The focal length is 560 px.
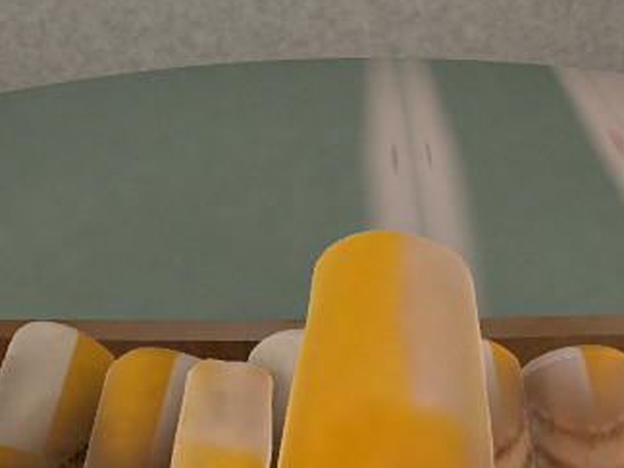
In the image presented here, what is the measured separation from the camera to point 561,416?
0.279m

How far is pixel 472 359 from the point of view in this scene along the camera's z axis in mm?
185

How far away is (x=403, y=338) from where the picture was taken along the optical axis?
0.580 feet

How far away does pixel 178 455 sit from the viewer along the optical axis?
0.262 m

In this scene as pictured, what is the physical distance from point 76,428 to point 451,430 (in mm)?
258

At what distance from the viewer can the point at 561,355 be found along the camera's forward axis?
30.5 cm

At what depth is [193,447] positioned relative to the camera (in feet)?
0.852

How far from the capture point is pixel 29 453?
28.6 cm

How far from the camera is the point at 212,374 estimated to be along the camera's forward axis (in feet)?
0.956

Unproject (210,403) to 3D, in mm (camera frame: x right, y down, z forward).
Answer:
(-54, 87, 278)

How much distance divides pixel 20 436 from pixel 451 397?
0.263 m

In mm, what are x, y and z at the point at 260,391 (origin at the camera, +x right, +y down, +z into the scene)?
(-28, 84, 291)

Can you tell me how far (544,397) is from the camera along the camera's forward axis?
29.6cm

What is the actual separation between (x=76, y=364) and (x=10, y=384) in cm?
4.7

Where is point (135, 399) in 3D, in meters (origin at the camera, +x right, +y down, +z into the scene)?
(-0.104, 0.094, 0.305)

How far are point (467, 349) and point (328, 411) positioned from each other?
5.7 centimetres

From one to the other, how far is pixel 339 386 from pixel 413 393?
0.023 m

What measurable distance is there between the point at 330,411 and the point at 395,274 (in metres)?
0.061
